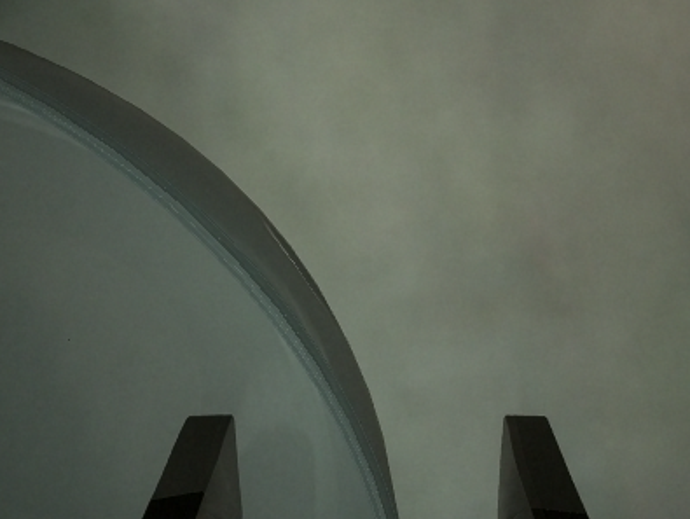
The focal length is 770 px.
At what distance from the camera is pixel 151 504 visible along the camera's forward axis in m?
0.101

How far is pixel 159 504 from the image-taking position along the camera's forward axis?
100 mm

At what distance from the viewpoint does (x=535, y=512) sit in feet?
0.312

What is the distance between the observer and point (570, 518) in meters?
0.094

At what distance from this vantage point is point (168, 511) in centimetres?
9.9

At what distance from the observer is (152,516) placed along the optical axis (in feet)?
0.323
